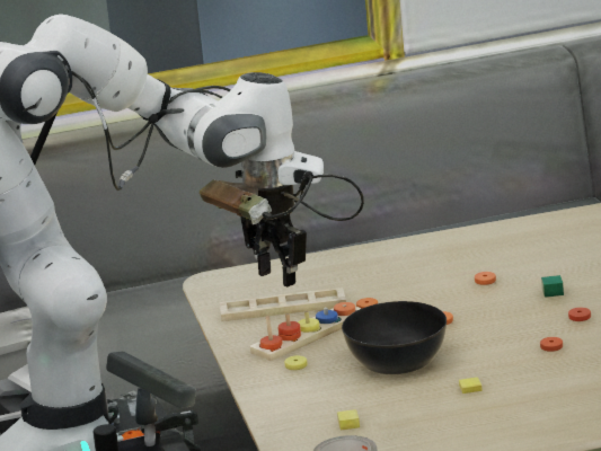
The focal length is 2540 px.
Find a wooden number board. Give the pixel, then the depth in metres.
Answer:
[276, 353], 4.163 metres

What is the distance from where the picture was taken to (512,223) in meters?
4.606

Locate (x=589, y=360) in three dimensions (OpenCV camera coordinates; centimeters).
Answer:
(46.1, 21.5, 405.3)

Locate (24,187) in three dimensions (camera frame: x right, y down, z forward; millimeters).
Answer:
(-411, -56, 3782)

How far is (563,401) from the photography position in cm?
392.5

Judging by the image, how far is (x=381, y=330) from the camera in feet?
13.694

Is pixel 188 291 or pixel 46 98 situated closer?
pixel 46 98

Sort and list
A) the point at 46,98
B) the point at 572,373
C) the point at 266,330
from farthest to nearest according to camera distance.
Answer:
the point at 266,330 → the point at 572,373 → the point at 46,98

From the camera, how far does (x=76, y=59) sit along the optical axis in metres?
3.790

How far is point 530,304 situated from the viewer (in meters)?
4.270

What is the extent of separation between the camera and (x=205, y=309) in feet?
14.363

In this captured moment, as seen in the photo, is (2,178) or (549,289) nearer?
(2,178)

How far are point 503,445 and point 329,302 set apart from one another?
24.09 inches

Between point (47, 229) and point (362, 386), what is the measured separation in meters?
0.567

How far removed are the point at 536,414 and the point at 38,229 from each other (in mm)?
810

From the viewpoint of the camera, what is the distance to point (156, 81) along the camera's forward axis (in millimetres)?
4024

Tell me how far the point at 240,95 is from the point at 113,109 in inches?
9.05

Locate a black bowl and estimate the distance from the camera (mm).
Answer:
[383, 328], 4175 mm

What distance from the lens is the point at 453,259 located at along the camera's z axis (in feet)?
14.691

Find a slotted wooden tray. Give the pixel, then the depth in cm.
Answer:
(329, 300), 432.9 cm
